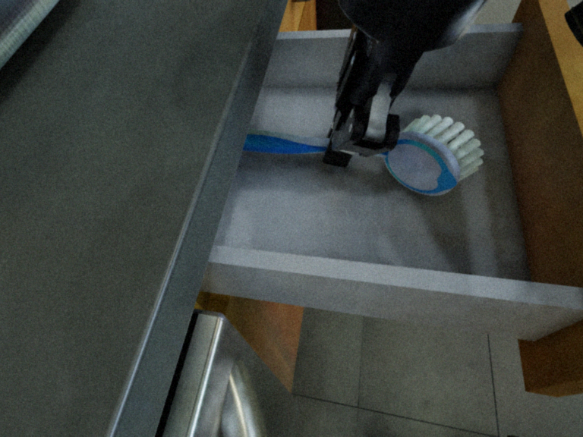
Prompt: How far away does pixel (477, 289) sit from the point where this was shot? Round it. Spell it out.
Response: Twenty centimetres

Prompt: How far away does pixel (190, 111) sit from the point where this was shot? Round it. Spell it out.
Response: Twenty centimetres

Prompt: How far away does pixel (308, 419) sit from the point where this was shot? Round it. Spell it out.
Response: Eighty-six centimetres

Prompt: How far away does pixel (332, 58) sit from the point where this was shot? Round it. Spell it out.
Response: Thirty-five centimetres

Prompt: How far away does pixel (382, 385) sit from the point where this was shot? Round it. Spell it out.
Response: Eighty-eight centimetres

